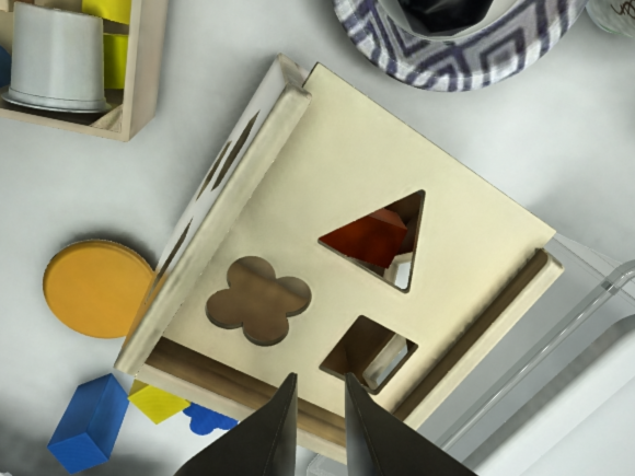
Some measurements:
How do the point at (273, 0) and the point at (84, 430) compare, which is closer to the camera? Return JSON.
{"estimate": "point at (273, 0)"}
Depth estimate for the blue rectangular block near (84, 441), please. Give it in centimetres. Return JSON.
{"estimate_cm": 32.6}
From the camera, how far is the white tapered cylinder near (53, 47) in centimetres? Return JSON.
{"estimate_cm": 23.0}
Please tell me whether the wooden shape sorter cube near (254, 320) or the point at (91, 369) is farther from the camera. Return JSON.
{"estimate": "point at (91, 369)"}
